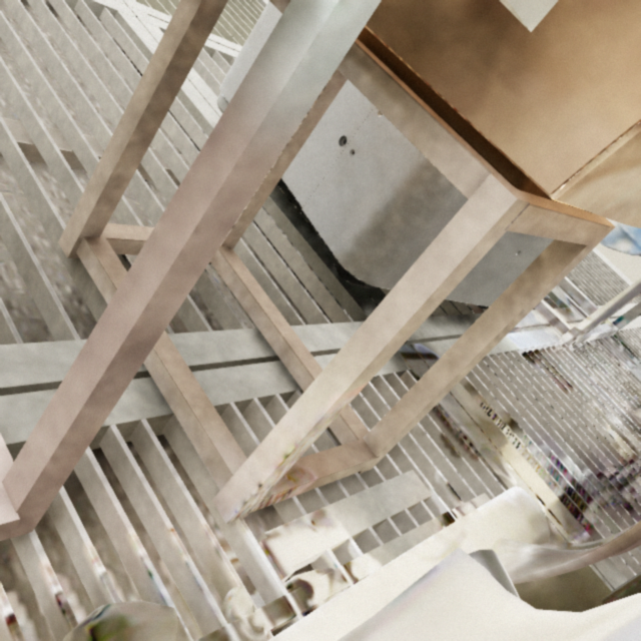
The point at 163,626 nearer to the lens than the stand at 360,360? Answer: yep
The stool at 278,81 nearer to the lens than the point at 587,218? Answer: yep
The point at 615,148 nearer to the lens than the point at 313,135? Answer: yep
